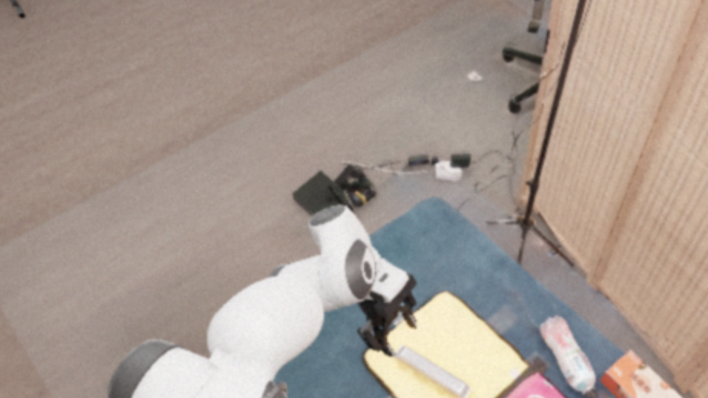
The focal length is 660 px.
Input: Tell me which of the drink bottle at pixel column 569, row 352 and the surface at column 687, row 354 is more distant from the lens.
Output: surface at column 687, row 354
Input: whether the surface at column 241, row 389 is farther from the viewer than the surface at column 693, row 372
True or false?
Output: false
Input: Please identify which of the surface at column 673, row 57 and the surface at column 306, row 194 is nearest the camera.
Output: surface at column 673, row 57
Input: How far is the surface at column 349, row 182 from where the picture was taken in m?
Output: 2.79
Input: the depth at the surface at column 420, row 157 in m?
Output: 2.84
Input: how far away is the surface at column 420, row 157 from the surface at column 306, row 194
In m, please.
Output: 0.51
